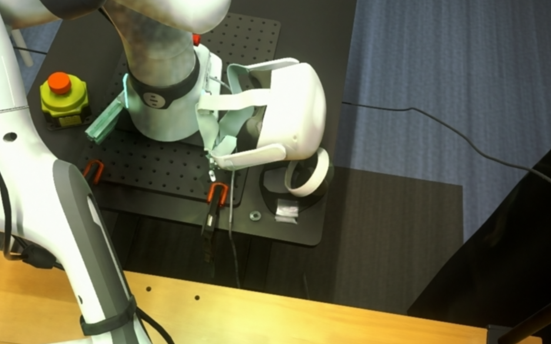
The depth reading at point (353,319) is 98 cm.
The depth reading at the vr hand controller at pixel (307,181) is 99 cm.
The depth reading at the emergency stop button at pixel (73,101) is 111 cm.
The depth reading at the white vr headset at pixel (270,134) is 93 cm.
